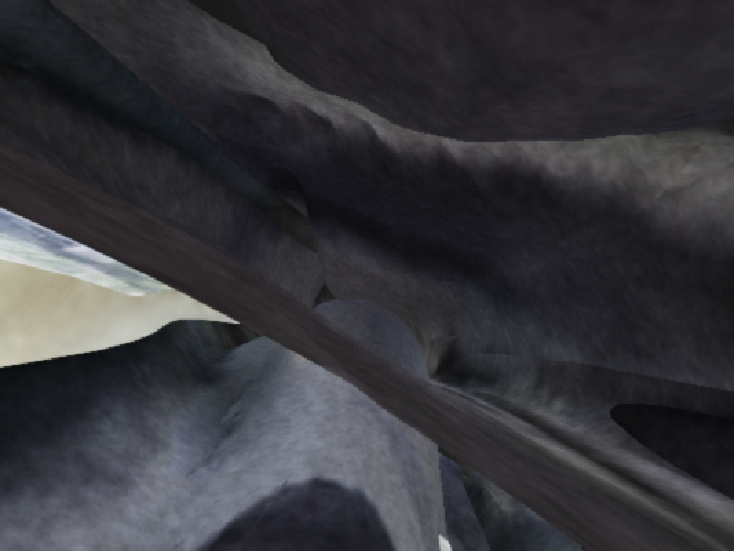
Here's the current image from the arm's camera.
Looking through the camera, pixel (243,259) is about 200 mm away.
Ranking pixel (189,488) and pixel (72,316) by depth, the farther comes out as pixel (72,316).
Seen from the camera, pixel (269,434) lies at a depth of 103 mm.
The nearer to the camera, of pixel (230,4) and pixel (590,434), is pixel (230,4).
Pixel (112,336) sits 640 mm from the camera.
The actual distance between pixel (189,488) and pixel (243,259) is close to 127 mm.
The 3D distance between pixel (269,434) and pixel (72,316) comes to 699 mm.
